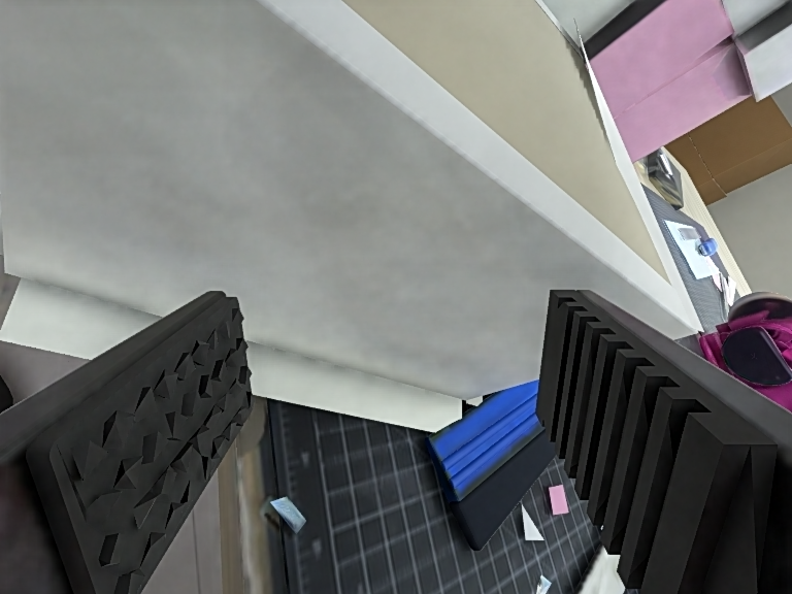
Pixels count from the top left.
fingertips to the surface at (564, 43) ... 0.180 m
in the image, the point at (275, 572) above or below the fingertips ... below
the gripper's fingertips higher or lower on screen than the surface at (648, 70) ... lower
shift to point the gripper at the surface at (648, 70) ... 0.220 m right, 0.109 m up
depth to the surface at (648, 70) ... 0.360 m
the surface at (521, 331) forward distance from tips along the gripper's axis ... 0.047 m
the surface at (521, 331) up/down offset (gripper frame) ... 0.016 m down
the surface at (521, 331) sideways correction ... 0.036 m right
